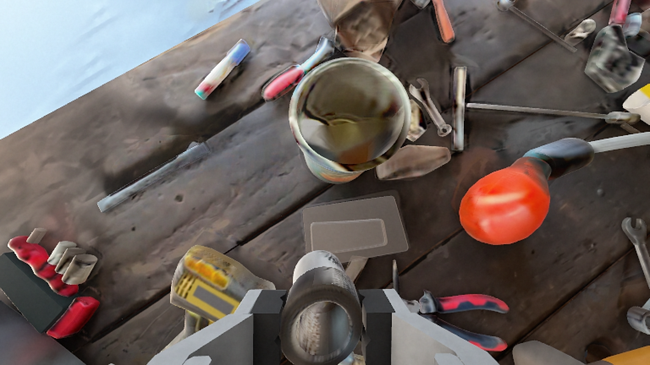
distance from the flat steel file at (153, 176) to the thin metal spanner at (644, 257) is roughly 0.721 m
distance from the red handled scraper at (272, 89) to the plastic packaging at (322, 225) is roughly 0.210 m
distance from point (467, 296) to the socket at (332, 313) is roughly 0.279 m
distance from the cup at (337, 122) to point (63, 348) is roughly 0.455 m
distance from point (292, 339) to point (200, 340) is roughly 0.029 m
distance from point (223, 78) to point (52, 347) is roughly 0.406 m
Relative to the camera, the plastic packaging at (322, 225) sits at a depth of 0.284 m.
